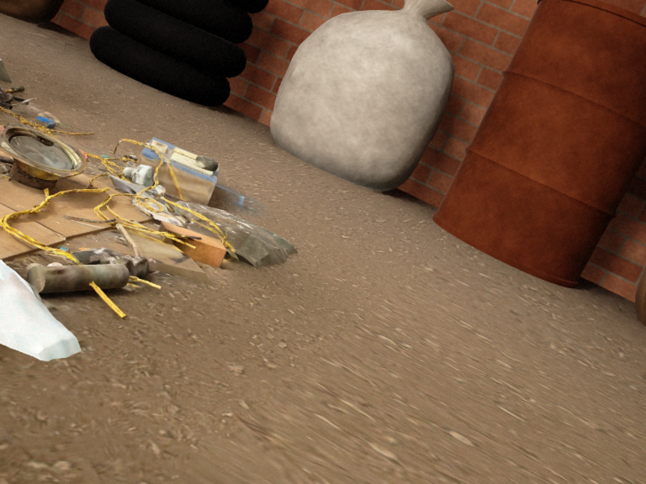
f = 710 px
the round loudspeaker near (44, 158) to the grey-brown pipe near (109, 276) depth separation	24.7 cm
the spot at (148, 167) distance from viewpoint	127.5 cm
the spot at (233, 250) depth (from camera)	113.1 cm
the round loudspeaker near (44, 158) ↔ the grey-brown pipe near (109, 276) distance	34.1 cm
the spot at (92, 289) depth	78.3 cm
